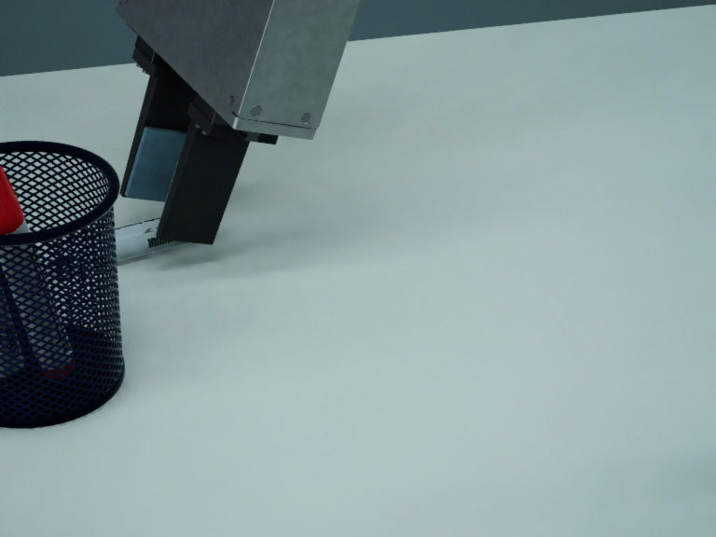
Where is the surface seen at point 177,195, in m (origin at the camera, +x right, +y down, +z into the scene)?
(-0.087, -0.035, 1.099)

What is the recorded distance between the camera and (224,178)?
43.55 inches

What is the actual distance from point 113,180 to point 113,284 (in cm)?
4.7

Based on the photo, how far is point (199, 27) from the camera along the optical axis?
107.6 centimetres

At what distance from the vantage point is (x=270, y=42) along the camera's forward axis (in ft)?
3.370

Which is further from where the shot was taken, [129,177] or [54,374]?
[129,177]

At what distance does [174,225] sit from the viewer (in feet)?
3.635

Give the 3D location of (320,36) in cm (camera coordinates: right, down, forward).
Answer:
(-1.7, -10.6, 103.8)

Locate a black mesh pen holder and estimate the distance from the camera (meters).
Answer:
[59,398], 1.003 meters

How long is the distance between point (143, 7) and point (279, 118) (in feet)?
0.406

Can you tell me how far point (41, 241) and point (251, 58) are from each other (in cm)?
14.1

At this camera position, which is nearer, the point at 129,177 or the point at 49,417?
the point at 49,417

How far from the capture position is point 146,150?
113.7 centimetres

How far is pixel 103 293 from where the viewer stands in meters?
0.998

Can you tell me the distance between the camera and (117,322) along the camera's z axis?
102.1 cm

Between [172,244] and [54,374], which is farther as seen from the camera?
[172,244]

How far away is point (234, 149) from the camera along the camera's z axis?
1.100 metres

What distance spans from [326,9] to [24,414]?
228 millimetres
